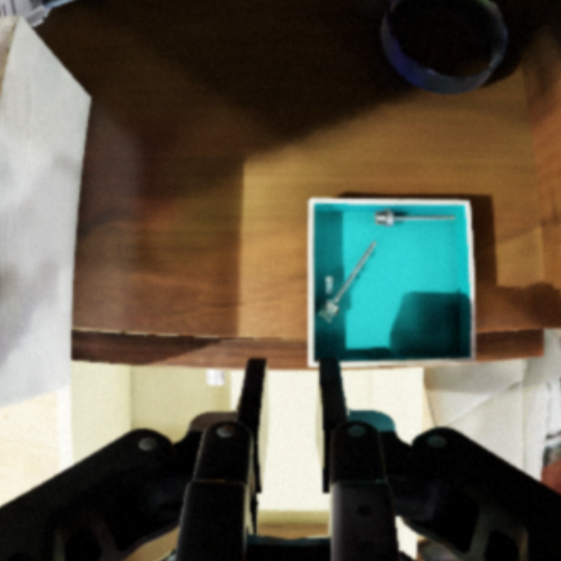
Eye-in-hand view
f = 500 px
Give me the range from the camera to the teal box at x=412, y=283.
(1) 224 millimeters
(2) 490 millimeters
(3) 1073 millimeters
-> 1
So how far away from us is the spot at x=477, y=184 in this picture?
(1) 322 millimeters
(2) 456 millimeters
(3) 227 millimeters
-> 3
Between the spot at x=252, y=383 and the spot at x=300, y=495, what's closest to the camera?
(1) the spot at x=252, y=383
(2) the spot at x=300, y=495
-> 1
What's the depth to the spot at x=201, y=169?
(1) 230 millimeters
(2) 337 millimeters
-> 1
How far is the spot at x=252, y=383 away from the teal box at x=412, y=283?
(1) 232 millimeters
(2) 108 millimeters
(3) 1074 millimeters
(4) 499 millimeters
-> 2
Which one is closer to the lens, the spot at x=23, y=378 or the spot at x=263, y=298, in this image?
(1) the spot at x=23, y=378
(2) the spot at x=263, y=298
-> 1
